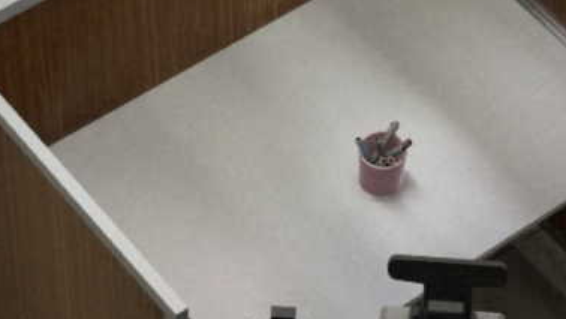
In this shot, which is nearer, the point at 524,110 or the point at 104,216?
the point at 104,216

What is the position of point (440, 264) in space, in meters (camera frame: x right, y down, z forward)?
(0.229, 0.152, 3.632)

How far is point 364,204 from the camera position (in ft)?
15.763

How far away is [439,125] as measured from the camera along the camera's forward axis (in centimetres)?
493.0

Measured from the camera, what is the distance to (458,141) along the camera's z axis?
16.092ft

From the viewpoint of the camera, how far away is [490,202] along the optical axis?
4813 mm

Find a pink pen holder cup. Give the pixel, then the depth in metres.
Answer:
(378, 186), 4.789 metres

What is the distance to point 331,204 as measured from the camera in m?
4.803

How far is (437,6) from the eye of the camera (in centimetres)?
512.2

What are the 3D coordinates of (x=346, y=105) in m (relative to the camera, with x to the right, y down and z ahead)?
(0.126, -0.107, 4.955)

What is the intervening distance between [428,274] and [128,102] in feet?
4.723

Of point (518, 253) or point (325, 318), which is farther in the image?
point (518, 253)

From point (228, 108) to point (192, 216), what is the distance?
0.901ft

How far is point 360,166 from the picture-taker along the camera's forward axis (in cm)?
478.7

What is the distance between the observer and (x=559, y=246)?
223.30 inches

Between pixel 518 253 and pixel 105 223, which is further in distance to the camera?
pixel 518 253

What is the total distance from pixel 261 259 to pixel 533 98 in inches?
26.51

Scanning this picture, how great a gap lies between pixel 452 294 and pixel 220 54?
149.7cm
